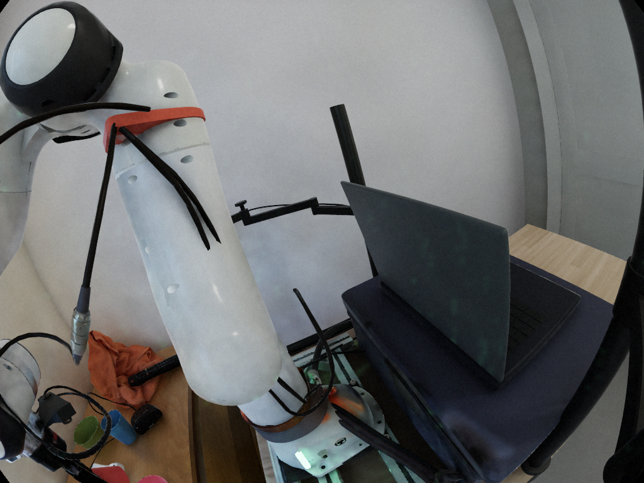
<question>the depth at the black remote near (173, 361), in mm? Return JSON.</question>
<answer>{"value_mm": 724}</answer>
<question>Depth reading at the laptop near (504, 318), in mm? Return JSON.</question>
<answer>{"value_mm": 220}</answer>
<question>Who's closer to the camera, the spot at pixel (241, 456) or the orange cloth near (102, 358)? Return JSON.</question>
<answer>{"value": "orange cloth near (102, 358)"}</answer>
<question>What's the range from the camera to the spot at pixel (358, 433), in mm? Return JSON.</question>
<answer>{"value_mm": 365}</answer>
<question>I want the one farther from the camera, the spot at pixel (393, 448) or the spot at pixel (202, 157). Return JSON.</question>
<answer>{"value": "spot at pixel (393, 448)"}</answer>
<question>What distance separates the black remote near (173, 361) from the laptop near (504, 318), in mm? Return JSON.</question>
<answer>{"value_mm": 884}</answer>
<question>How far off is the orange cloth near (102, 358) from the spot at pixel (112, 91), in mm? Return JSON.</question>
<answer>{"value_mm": 848}</answer>
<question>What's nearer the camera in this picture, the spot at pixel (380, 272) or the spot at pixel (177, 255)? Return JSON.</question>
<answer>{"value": "spot at pixel (177, 255)"}</answer>
